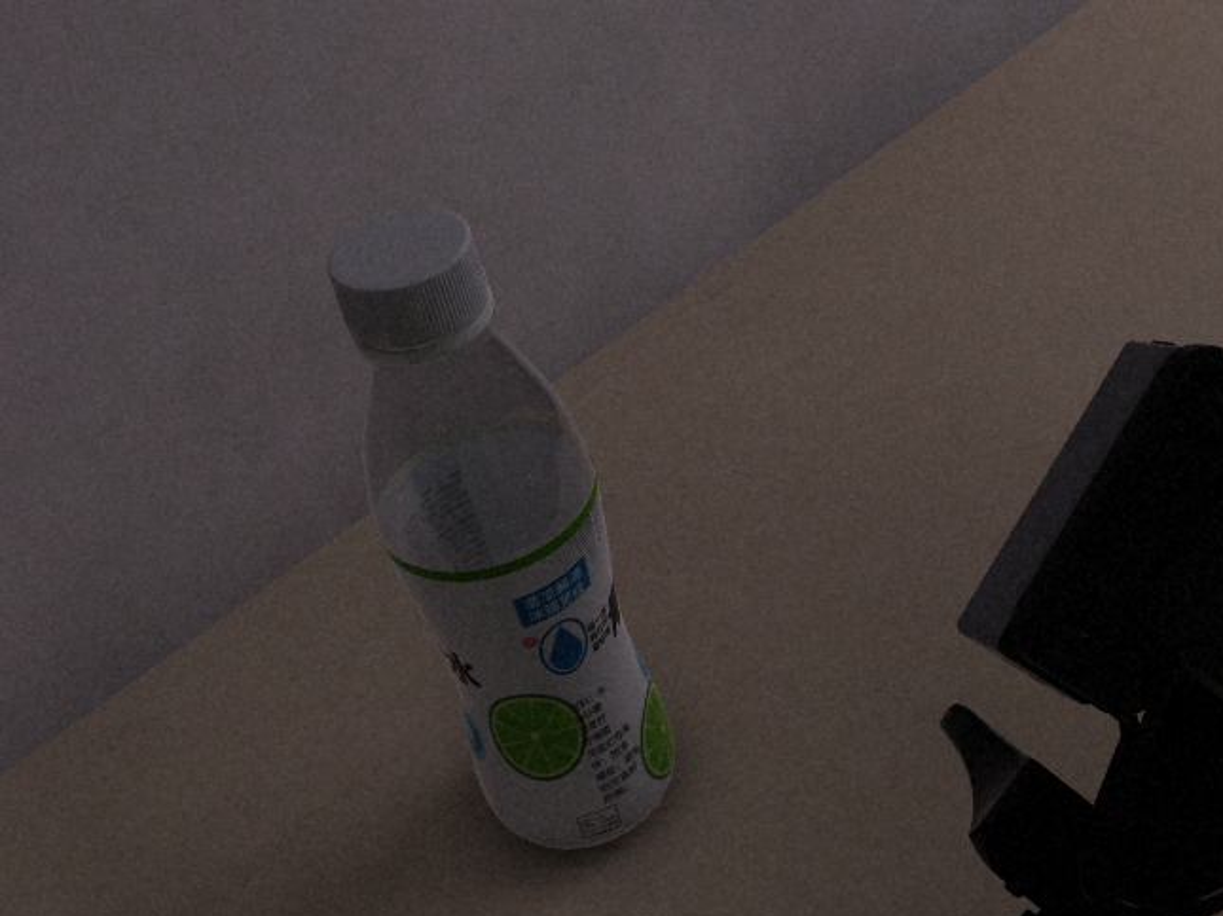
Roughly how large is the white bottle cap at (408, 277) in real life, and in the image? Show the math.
True size ≈ 4.0 cm
Opposite edges: (337, 301), (477, 254)
Size in pixels = √((477 - 337)² + (301 - 254)²) = 148 px
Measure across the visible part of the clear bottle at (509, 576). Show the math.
True size ≈ 6.1 cm
Opposite edges: (417, 610), (608, 541)
Size in pixels = √((608 - 417)² + (610 - 541)²) = 203 px
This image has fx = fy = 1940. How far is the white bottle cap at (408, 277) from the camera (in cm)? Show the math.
Depth = focal length · true size / size in pixels = 1940 · 4.0 / 148 = 52.4 cm
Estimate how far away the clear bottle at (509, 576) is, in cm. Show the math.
Depth = focal length · true size / size in pixels = 1940 · 6.1 / 203 = 58.3 cm
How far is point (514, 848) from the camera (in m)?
0.664
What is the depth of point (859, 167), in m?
0.938
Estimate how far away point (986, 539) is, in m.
0.734
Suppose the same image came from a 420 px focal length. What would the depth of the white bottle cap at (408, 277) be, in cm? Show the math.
Depth = focal length · true size / size in pixels = 420 · 4.0 / 148 = 11.4 cm
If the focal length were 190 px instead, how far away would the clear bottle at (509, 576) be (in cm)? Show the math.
Depth = focal length · true size / size in pixels = 190 · 6.1 / 203 = 5.7 cm
